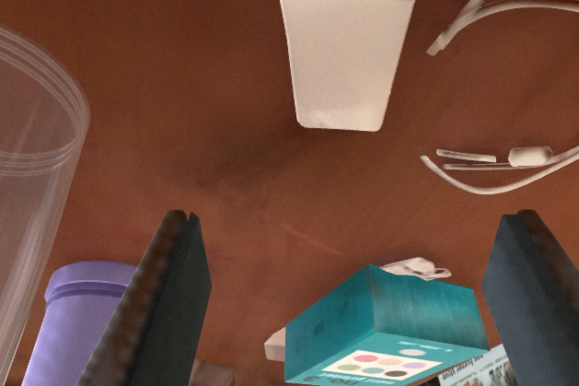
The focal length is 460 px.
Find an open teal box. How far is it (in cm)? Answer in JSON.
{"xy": [352, 342], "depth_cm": 29.6}
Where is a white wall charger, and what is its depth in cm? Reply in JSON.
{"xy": [356, 58], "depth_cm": 14.1}
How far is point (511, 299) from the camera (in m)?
0.088
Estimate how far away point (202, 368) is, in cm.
45.5
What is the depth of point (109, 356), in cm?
6.4
